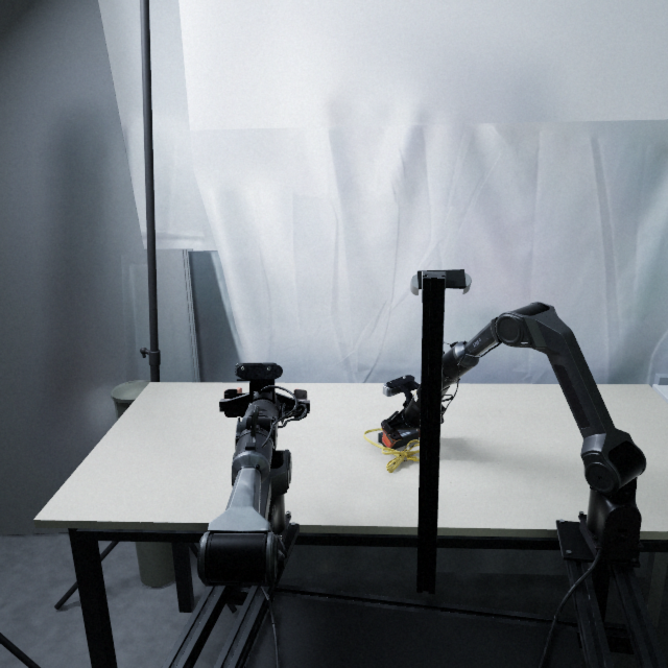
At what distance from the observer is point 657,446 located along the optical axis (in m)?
1.52

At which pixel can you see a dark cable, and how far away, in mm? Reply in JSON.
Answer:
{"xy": [555, 617], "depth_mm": 1038}

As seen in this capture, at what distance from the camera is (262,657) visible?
3.236 ft

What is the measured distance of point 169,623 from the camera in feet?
6.79

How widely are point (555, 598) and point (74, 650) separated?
4.859 feet

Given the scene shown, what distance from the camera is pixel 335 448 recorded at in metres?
1.55

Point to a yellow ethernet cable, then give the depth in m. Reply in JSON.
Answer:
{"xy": [391, 451], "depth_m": 1.469}

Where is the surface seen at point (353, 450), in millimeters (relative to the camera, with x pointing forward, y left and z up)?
(1535, -44, -266)

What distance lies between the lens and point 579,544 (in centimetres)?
117.4

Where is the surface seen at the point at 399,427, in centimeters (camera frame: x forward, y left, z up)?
(145.2, -14.1, -20.2)

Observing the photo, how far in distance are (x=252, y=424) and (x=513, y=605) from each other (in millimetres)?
1480

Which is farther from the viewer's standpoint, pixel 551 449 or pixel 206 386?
pixel 206 386

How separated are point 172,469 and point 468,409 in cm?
75.3

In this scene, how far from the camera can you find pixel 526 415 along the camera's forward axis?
5.537 ft

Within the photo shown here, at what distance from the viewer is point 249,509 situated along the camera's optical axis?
893 mm

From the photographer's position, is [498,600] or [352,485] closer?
[352,485]

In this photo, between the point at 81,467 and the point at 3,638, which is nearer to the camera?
the point at 81,467

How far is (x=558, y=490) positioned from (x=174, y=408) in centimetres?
97.9

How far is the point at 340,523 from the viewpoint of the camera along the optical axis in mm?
1263
